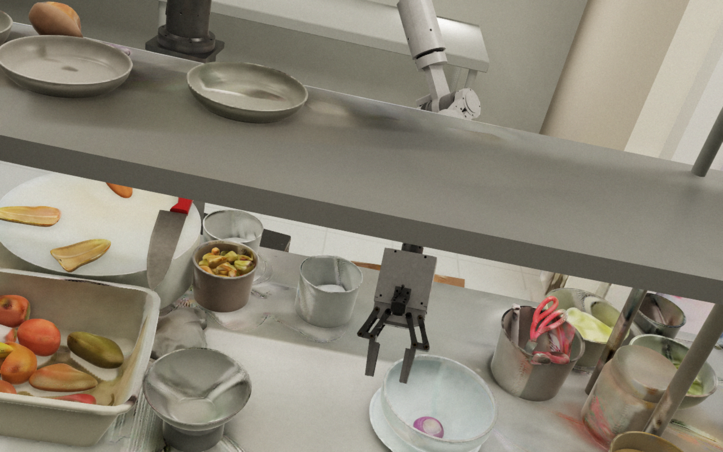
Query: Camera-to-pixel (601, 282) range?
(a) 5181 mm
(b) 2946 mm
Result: b
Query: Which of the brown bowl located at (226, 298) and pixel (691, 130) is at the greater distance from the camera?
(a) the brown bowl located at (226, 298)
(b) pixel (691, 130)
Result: b
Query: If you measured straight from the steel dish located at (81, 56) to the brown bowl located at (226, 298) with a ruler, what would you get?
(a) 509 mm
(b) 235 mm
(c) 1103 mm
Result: a
